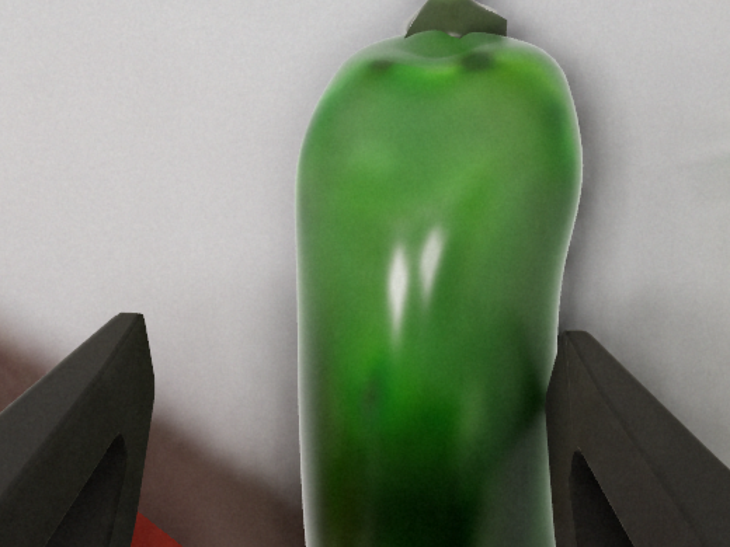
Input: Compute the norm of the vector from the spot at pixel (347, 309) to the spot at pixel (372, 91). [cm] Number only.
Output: 2.8
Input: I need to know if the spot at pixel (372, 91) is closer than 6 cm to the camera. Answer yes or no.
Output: no
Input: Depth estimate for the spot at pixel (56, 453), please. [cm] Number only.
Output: 7.9
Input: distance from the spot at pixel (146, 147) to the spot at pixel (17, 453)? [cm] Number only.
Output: 8.6
